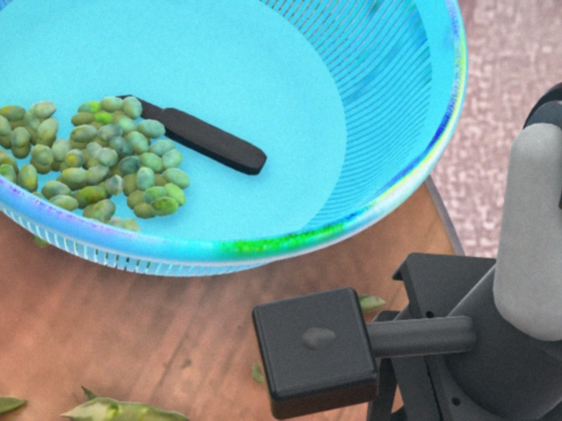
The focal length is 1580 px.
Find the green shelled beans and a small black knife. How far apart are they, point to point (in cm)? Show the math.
Green shelled beans: at (101, 137), depth ≈ 79.6 cm
Small black knife: at (183, 123), depth ≈ 81.4 cm
Offset across the image ≈ 4.0 cm
Depth offset = 81.4 − 79.6 = 1.8 cm
Straight-line distance = √(offset across the image² + depth offset²) = √(4.0² + 1.8²) = 4.4 cm
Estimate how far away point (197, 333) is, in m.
0.76
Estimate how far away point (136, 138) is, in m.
0.80
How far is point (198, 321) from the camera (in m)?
0.76
